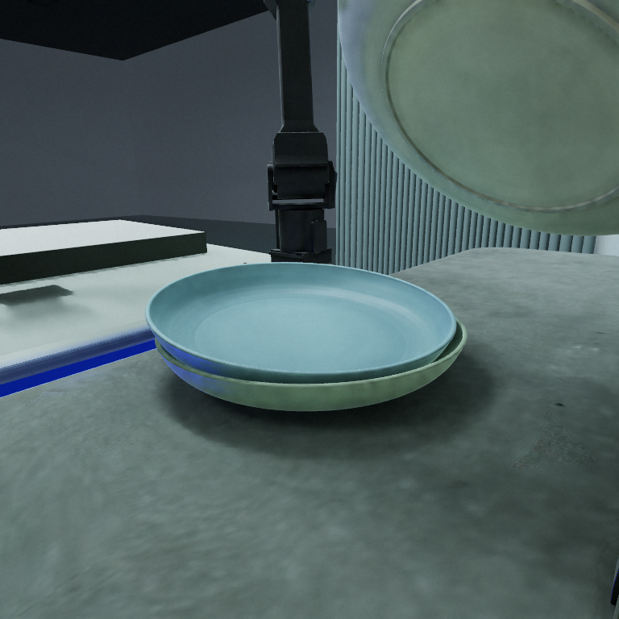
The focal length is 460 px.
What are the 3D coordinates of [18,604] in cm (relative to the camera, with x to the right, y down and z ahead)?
(-8.6, 8.7, 13.7)

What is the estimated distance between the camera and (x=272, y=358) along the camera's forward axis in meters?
0.28

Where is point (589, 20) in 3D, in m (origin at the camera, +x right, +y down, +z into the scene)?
(0.089, -0.092, 0.147)

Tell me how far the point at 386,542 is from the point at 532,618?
46 millimetres

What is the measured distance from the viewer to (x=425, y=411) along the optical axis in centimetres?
24.4

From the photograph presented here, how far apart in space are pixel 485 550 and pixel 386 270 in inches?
62.04

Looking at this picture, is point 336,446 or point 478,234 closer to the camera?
point 336,446

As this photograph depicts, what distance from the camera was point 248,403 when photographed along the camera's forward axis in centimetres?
23.0

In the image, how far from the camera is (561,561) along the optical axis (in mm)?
148

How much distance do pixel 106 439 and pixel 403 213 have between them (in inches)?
58.80

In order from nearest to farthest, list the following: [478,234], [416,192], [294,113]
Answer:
1. [294,113]
2. [478,234]
3. [416,192]

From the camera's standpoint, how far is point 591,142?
0.606ft

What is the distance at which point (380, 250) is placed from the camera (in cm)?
169.1

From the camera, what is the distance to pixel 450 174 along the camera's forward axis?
255 mm

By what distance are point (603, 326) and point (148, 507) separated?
1.181ft

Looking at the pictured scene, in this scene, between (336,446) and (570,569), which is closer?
(570,569)

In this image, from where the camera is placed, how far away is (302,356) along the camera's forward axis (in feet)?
0.93
